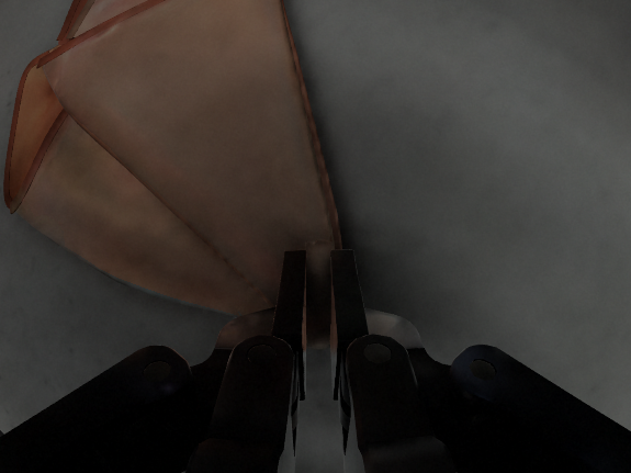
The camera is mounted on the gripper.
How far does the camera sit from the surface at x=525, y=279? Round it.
11 cm.

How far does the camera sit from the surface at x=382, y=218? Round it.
11 cm.

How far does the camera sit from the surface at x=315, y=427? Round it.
11 cm.

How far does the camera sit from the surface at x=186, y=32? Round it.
11 cm.

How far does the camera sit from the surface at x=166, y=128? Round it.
11 cm.

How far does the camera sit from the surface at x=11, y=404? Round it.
12 cm.

